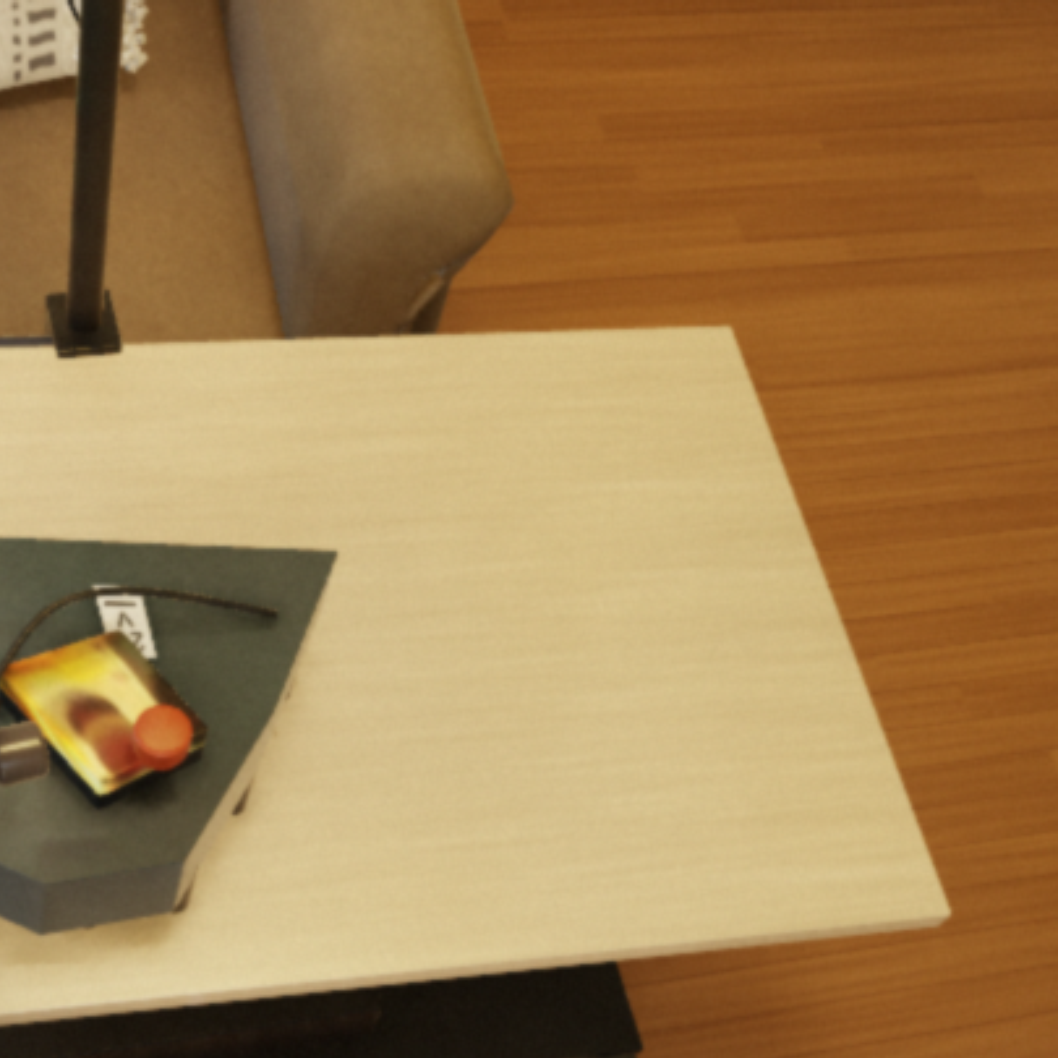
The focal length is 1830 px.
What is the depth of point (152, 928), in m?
1.374
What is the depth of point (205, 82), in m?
2.240
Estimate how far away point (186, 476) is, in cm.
159.7
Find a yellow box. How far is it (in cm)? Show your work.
Location: (121, 719)
Edges: (49, 653), (160, 778)
Apparent size = √((160 − 49)² + (778 − 653)²) = 167 px
Real size ≈ 11.5 cm
Depth = focal length × real size / apparent size = 1830 × 11.5 / 167 = 126.0 cm
